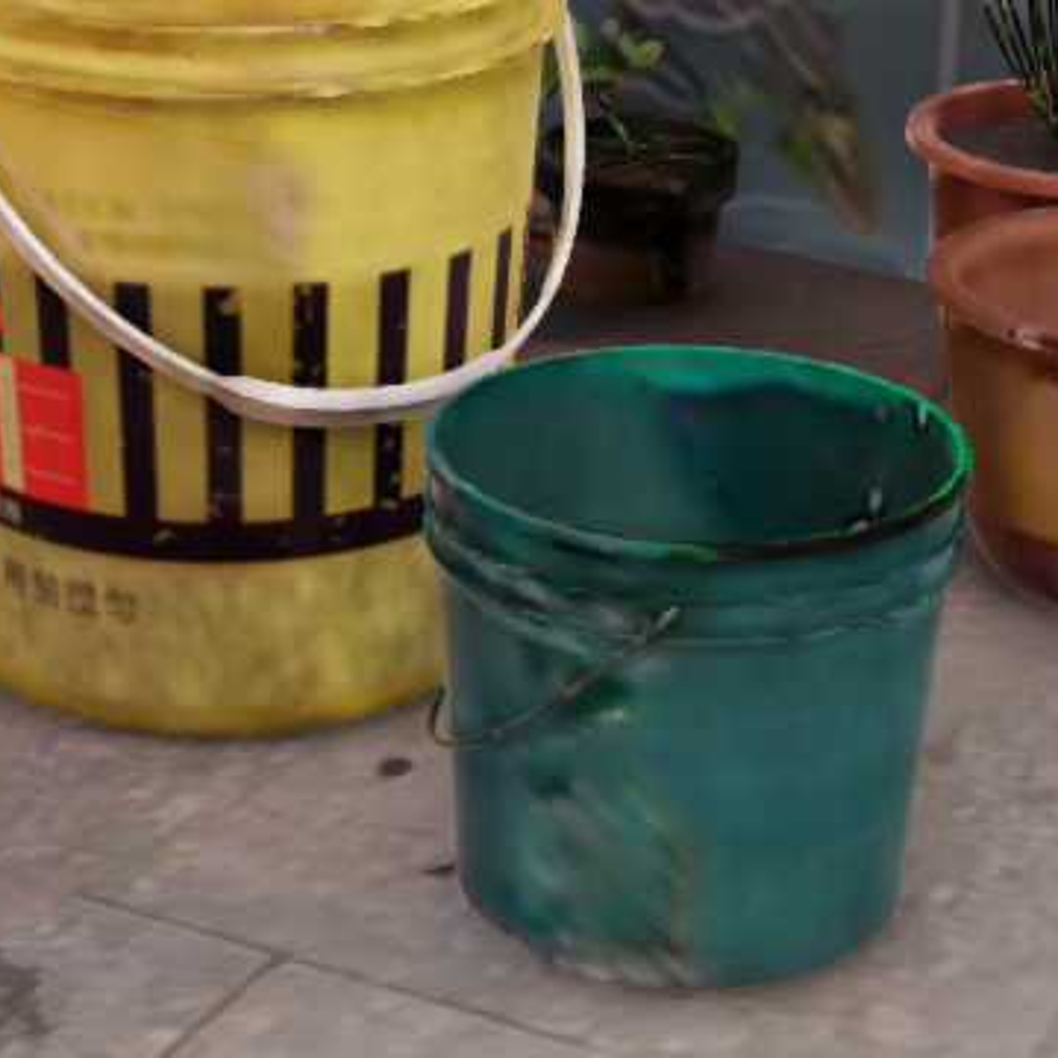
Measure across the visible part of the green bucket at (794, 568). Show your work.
Actual span ≈ 19.0 cm
Edges: (444, 668), (933, 668)
Span in pixels = 933 − 444 = 489 px
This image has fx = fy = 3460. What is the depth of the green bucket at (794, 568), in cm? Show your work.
Distance from the camera = focal length × actual span ÷ span in pixels = 3460 × 19.0 ÷ 489 = 134.4 cm
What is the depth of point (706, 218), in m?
2.01
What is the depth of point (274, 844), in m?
1.44
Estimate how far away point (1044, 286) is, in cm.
173.8
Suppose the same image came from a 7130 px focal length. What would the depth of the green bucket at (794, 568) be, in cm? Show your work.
Distance from the camera = focal length × actual span ÷ span in pixels = 7130 × 19.0 ÷ 489 = 277.0 cm
